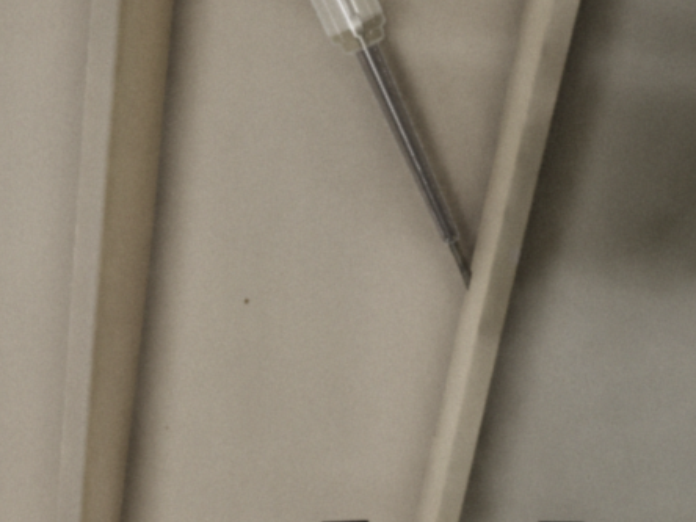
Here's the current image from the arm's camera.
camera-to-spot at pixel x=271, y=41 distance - 22cm.
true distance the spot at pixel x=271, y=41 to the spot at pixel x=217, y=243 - 5cm.
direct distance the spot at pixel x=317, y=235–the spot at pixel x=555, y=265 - 6cm.
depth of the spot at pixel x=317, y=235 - 23cm.
